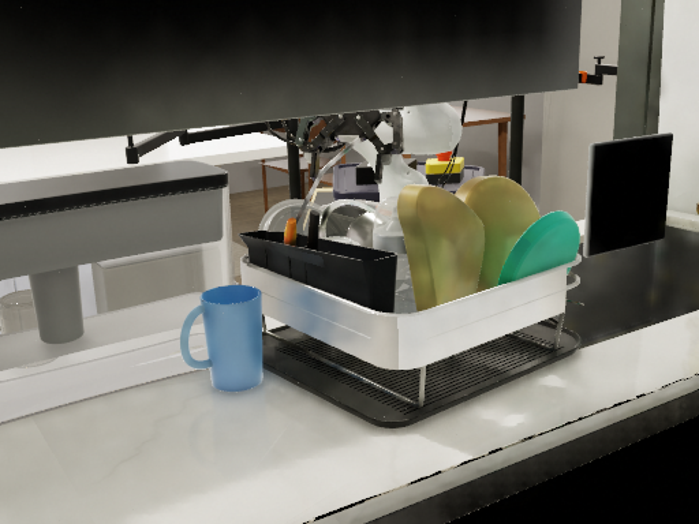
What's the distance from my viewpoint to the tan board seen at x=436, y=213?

0.995 meters

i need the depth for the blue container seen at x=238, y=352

1.017 meters

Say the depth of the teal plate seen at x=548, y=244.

1.021 meters

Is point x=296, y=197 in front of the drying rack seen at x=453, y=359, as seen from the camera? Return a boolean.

false

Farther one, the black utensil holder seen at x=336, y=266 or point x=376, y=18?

the black utensil holder seen at x=336, y=266

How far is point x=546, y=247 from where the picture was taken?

1.022 meters

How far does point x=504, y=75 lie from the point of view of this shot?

0.771 meters

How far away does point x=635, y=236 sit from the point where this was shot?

0.910 meters

